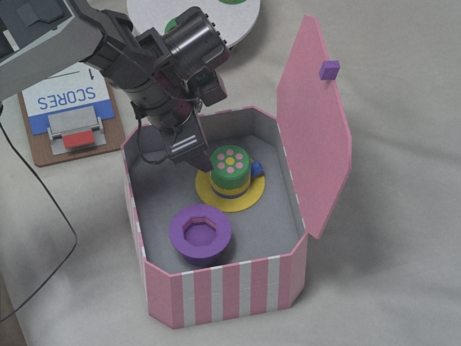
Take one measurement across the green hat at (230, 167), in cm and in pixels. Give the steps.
Physical size ≈ 5.6 cm
Edges: (230, 145), (230, 189)
Apparent size = 189 - 145 = 44 px
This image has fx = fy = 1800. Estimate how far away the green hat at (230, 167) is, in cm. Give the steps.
Distance from the camera = focal length × physical size / apparent size = 1800 × 5.6 / 44 = 229.1 cm
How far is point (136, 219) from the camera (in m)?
2.18
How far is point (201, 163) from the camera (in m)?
2.13
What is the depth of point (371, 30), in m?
2.50
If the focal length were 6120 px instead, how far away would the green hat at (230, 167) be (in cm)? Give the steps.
Distance from the camera = focal length × physical size / apparent size = 6120 × 5.6 / 44 = 778.9 cm
